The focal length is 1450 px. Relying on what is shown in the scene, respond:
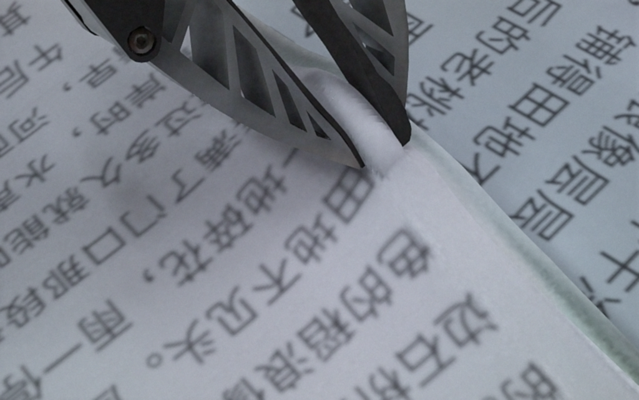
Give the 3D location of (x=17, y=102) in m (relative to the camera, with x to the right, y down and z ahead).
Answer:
(-0.086, -0.027, 0.411)

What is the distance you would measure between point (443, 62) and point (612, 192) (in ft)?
0.229

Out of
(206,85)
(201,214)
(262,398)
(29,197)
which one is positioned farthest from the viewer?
(29,197)

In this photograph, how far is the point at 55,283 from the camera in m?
0.354

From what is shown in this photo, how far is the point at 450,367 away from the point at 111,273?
87 millimetres

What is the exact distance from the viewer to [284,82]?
0.310 meters

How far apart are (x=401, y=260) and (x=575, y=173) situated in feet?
0.319

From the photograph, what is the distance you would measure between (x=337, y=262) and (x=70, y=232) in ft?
0.242

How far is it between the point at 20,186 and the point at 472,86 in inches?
5.42

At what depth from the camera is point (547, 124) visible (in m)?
0.421

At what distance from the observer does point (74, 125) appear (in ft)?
1.297

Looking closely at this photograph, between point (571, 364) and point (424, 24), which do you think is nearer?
point (571, 364)

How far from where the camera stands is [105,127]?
39.0 centimetres

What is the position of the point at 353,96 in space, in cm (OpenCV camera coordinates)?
(0.8, -2.3, 32.9)

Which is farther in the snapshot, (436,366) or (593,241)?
(593,241)

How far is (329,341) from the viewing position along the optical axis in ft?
1.075

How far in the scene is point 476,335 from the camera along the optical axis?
322 mm

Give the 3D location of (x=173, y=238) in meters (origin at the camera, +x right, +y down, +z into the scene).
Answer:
(-0.036, 0.009, 0.352)

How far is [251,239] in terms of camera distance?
346 mm

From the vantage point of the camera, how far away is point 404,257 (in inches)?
13.02

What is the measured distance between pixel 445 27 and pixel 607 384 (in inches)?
6.56

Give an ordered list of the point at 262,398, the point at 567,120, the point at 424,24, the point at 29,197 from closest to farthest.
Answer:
the point at 262,398 < the point at 29,197 < the point at 567,120 < the point at 424,24

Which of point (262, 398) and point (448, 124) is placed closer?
point (262, 398)
